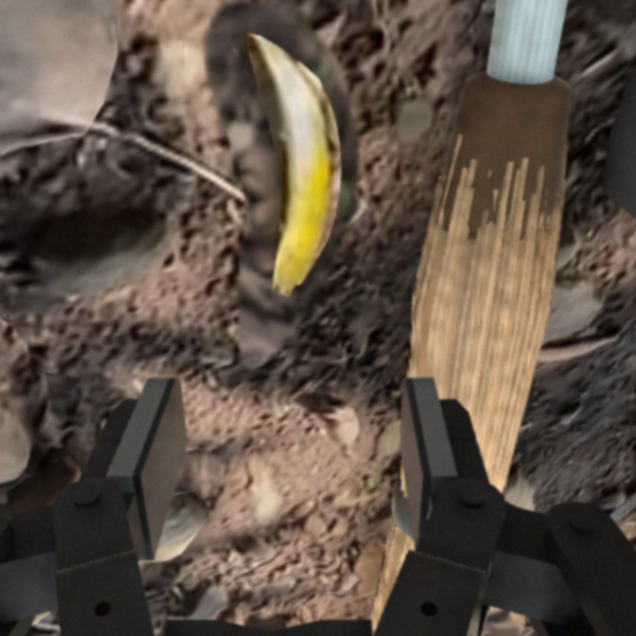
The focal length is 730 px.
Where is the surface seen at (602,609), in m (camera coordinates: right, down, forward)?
(0.043, 0.044, 0.111)

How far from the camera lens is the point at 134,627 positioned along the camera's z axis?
103 mm

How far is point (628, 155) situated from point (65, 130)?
0.887ft

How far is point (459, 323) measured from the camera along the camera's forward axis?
31.2cm

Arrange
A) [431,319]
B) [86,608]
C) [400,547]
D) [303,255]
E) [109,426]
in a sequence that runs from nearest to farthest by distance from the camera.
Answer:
[86,608], [109,426], [431,319], [303,255], [400,547]

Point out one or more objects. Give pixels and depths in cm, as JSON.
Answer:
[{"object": "broom", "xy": [454, 343], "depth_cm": 31.8}, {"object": "yellow leaf", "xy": [312, 125], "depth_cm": 30.6}]

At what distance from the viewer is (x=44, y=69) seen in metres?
0.194

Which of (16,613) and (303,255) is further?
(303,255)

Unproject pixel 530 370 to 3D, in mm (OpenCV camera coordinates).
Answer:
(101, 25, 347)

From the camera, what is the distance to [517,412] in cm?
36.0

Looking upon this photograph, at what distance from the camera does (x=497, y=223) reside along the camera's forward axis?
28.9 centimetres

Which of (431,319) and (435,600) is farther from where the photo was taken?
(431,319)

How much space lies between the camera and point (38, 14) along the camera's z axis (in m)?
0.191

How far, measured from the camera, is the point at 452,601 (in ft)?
0.348

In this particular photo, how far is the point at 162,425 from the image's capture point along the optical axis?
0.513 feet

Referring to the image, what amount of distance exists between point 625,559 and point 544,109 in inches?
7.62

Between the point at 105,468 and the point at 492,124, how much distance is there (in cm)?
19.4

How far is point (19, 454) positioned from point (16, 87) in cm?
18.6
